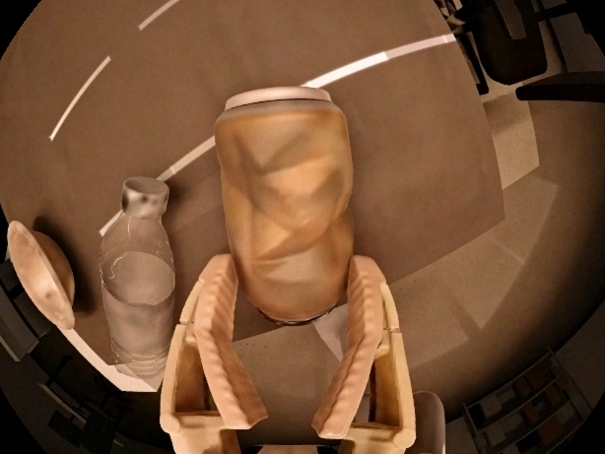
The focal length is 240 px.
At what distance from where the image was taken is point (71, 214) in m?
0.164

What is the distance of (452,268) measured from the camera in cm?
121.2

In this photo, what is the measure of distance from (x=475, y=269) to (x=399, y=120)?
5.050 feet

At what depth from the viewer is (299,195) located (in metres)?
0.096

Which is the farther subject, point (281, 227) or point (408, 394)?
point (281, 227)

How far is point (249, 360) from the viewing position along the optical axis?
151.3cm

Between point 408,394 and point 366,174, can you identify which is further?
point 366,174

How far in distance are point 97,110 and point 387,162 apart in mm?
237

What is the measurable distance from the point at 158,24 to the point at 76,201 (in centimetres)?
17.9

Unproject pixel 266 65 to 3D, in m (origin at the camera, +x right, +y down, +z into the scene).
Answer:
(-0.023, -0.103, 0.126)

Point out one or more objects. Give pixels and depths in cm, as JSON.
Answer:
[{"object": "orange can", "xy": [293, 264], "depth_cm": 10.8}, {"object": "office chair", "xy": [514, 61], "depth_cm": 37.8}, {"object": "white bowl", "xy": [45, 263], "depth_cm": 13.3}, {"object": "clear plastic bottle", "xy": [128, 265], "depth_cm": 11.4}]

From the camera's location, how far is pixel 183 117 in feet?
0.451

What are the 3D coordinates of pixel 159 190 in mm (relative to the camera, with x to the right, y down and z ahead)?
(-87, -22, 125)

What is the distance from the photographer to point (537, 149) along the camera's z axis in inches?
35.81

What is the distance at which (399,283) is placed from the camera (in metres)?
1.241

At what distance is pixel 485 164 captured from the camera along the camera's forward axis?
0.147 m

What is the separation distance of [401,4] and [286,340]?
1.590m

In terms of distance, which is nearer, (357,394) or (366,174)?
(357,394)
